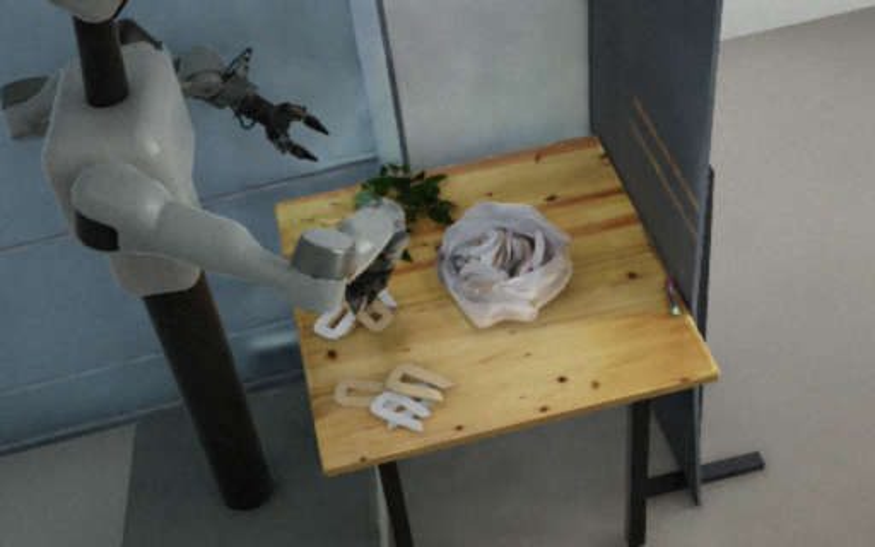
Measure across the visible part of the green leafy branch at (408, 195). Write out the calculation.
Actual size ~ 21.4 cm
Edge pixels: (364, 190), (452, 201)
Apparent size = sqrt((452 - 364)**2 + (201 - 190)**2) = 89 px
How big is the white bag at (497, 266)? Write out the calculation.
Actual size ~ 26.5 cm
Edge pixels: (459, 304), (545, 219)
Apparent size = sqrt((545 - 459)**2 + (304 - 219)**2) = 121 px
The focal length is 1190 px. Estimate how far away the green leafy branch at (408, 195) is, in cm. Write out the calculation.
Depth = focal length * actual size / apparent size = 1190 * 21.4 / 89 = 286.1 cm
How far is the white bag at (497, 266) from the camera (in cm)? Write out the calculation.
Depth = focal length * actual size / apparent size = 1190 * 26.5 / 121 = 260.6 cm
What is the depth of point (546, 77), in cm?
276.5
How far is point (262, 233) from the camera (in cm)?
292.4
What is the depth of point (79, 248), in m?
2.819
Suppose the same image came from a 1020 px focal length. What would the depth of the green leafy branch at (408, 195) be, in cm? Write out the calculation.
Depth = focal length * actual size / apparent size = 1020 * 21.4 / 89 = 245.3 cm
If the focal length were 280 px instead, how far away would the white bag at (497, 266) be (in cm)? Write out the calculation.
Depth = focal length * actual size / apparent size = 280 * 26.5 / 121 = 61.3 cm
